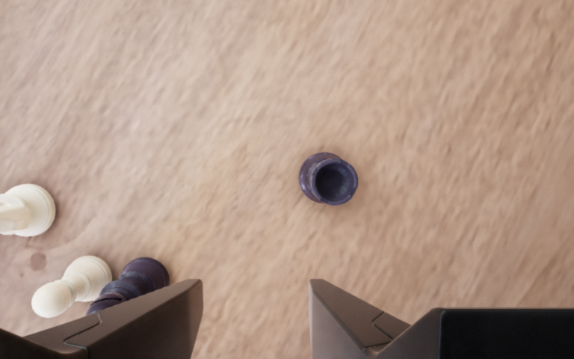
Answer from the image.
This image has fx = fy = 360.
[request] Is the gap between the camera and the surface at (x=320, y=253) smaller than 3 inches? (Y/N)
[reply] N
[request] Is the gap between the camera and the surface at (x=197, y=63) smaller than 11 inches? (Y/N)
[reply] Y
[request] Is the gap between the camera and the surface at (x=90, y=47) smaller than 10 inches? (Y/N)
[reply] Y
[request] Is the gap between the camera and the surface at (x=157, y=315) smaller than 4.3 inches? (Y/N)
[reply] Y
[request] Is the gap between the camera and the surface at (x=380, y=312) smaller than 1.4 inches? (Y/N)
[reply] N
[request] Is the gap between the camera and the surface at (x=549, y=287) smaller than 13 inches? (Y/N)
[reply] Y
